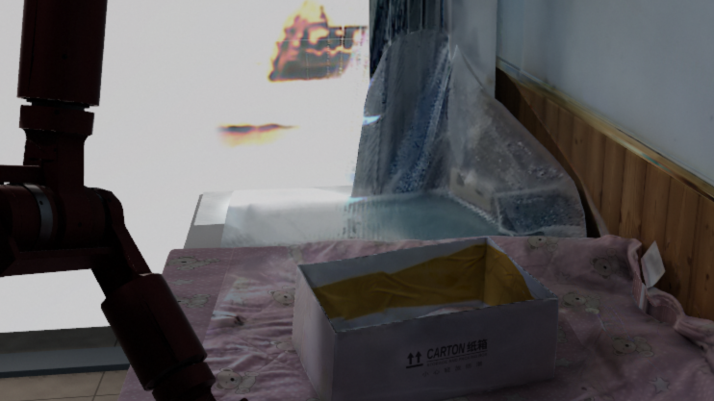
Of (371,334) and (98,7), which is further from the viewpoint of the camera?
(371,334)

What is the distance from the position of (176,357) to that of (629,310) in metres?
0.811

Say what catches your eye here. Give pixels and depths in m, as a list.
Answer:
- white cardboard box (382, 370): 1.052 m

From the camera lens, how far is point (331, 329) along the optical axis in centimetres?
103.5

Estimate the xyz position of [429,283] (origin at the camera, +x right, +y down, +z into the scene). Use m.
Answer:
(0.114, 0.129, 1.293)

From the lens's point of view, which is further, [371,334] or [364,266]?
[364,266]

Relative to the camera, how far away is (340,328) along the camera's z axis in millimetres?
1273

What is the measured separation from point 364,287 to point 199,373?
510mm

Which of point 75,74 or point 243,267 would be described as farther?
point 243,267

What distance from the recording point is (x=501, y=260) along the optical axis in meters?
1.250

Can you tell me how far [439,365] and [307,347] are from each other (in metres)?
0.196

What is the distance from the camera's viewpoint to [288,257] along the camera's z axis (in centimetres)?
157.2

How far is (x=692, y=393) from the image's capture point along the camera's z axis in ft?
3.547

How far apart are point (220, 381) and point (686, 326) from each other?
665mm

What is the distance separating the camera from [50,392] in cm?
222.3

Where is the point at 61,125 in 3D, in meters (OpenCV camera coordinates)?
(-0.270, -0.069, 0.765)

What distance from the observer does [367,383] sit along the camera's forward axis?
3.448ft

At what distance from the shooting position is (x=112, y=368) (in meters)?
2.322
